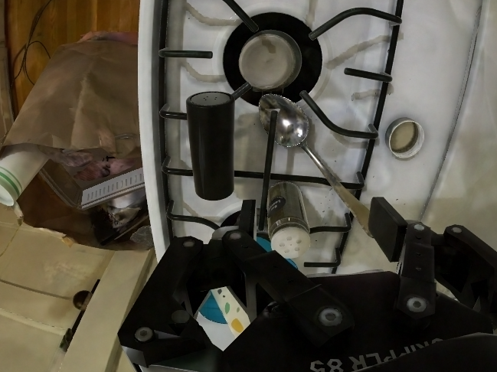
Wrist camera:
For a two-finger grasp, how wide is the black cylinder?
3.7 cm
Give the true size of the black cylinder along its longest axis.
9.6 cm
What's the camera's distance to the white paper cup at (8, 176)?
29.0 cm
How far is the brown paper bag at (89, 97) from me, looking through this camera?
38.7 cm
